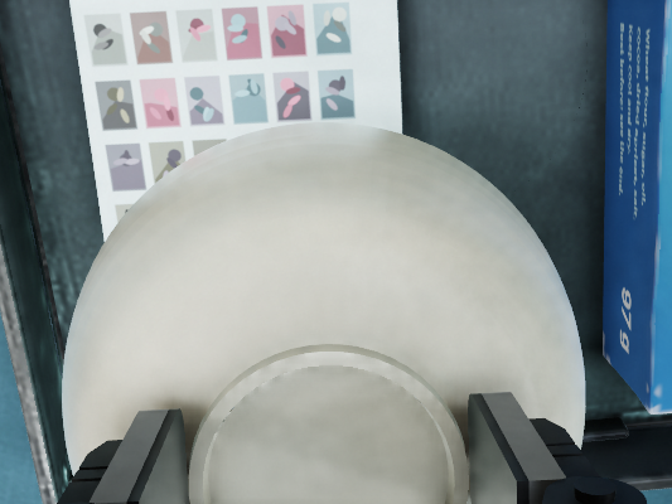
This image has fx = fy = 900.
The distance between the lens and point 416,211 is 16.4 cm.
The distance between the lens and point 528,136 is 29.1 cm.
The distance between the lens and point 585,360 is 32.0 cm.
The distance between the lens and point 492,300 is 16.1 cm.
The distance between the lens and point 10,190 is 27.6 cm.
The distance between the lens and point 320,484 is 15.5 cm.
